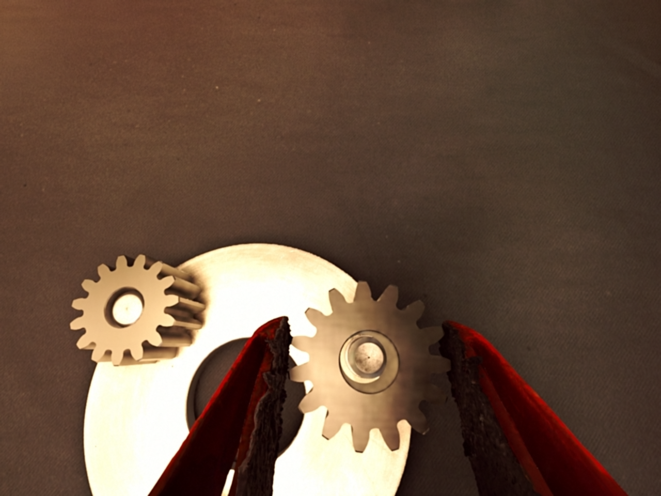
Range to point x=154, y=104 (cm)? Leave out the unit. 19.7
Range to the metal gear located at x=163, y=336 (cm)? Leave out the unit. 12.7
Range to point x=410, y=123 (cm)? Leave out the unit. 18.5
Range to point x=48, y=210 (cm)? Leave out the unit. 18.1
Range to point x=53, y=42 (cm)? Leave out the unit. 21.5
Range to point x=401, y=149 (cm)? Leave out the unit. 18.0
